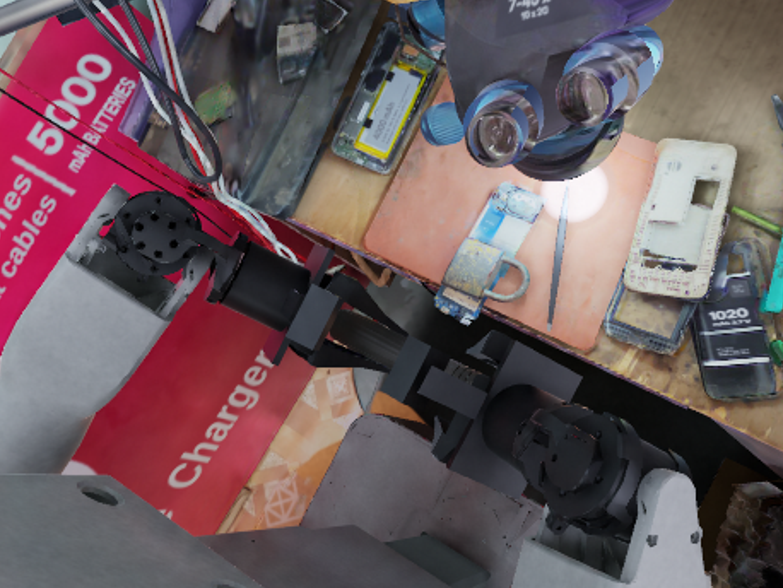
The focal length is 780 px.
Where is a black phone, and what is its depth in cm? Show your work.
Pixel: (727, 318)
Edge pixels: (718, 257), (745, 396)
Size in the image = √((745 - 718)² + (396 - 257)²) = 142 px
Real size ≈ 11.9 cm
Depth = focal length × real size / size in the image = 780 × 11.9 / 142 = 65.4 cm
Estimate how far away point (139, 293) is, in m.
0.669
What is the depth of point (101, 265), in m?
0.655
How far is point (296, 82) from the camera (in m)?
0.813
